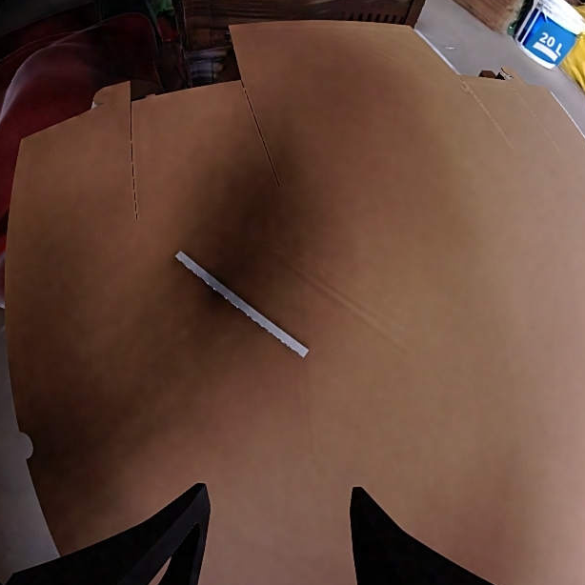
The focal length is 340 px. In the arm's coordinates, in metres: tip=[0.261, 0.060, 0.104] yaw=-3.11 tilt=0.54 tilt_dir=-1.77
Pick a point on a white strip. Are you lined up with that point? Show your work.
White strip: at (234, 300)
Where the gripper would land: (265, 449)
Gap right in the picture ≈ -0.024 m
Gap up in the picture ≈ 0.105 m
Picture right, in the arm's axes = (cos(yaw), sin(yaw)) = (cos(-3.11), sin(-3.11)) = (-1.000, -0.032)
Picture up, in the arm's axes = (-sin(yaw), cos(yaw)) = (0.032, -1.000)
Move = gap right × picture right + gap up × picture up = -0.024 × (-1.000, -0.032) + 0.105 × (0.032, -1.000) = (0.027, -0.104) m
Goal = tip + move = (0.261, 0.060) + (0.027, -0.104) = (0.288, -0.044) m
Distance to move = √(0.027² + (-0.104)²) = 0.107 m
Lined up (within 0.02 m)? 0.107 ≥ 0.02, so no
